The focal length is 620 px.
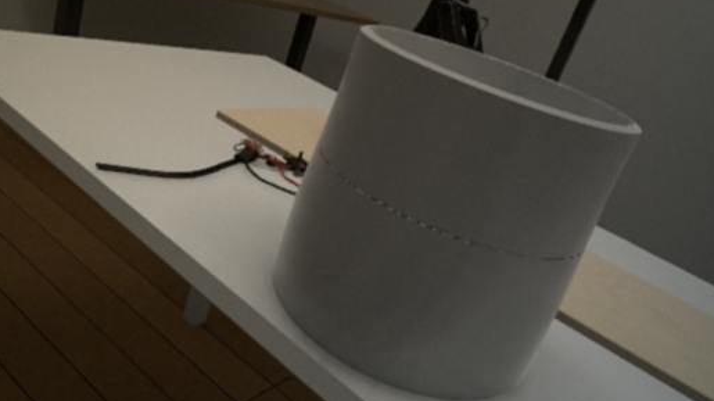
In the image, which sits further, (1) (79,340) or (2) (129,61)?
(1) (79,340)

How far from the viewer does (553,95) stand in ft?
1.96

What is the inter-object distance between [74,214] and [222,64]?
96.8cm

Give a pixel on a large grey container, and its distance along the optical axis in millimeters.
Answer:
(456, 297), 450 millimeters

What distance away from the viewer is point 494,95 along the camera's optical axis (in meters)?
0.41

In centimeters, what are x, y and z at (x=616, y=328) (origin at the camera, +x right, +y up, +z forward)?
(28.2, -13.9, 69.1)

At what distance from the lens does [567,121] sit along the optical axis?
0.41 meters

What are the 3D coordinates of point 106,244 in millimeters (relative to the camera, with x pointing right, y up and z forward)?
(-754, -133, 1832)

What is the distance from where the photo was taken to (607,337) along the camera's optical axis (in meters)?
0.66

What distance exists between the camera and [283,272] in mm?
529

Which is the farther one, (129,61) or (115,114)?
(129,61)

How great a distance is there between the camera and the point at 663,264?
100.3cm

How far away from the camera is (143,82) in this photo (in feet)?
3.17

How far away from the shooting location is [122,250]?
6.008 ft

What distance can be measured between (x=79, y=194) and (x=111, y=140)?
1.47 meters

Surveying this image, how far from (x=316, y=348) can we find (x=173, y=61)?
814mm

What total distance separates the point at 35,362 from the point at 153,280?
0.45m

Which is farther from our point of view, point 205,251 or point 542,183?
point 205,251
